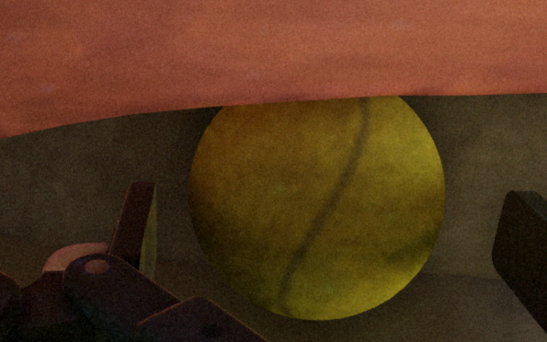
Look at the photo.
- measured depth of the surface at (529, 66): 105 mm
- measured depth of the tennis ball seen at (278, 168): 136 mm
- measured depth of the surface at (347, 241): 136 mm
- measured depth of the surface at (285, 176): 135 mm
- measured depth of the surface at (63, 252): 121 mm
- measured depth of the surface at (385, 187): 137 mm
- the surface at (28, 279) vs the surface at (453, 10) closest: The surface at (453, 10)
